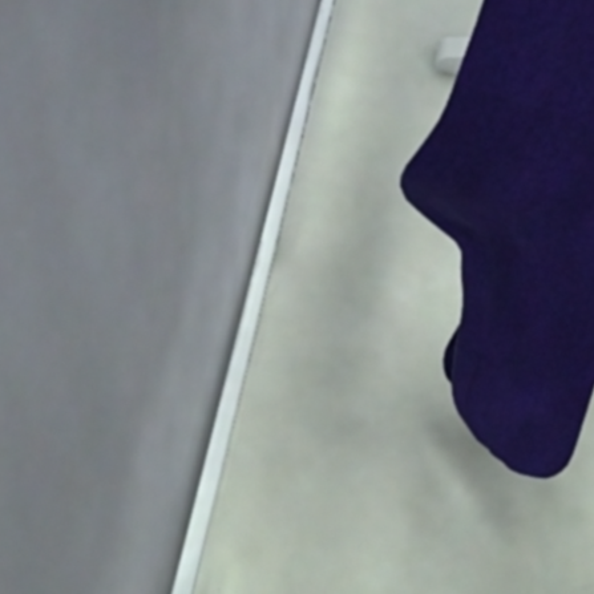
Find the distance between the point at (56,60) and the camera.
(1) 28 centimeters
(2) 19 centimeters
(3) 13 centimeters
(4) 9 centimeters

(2)

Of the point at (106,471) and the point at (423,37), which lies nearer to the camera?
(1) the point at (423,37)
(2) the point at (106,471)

(2)

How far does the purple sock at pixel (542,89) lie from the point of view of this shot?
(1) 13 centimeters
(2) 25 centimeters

(2)

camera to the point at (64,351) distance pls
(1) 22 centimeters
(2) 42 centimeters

(1)

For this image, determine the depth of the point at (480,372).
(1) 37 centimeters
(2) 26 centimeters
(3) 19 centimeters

(1)

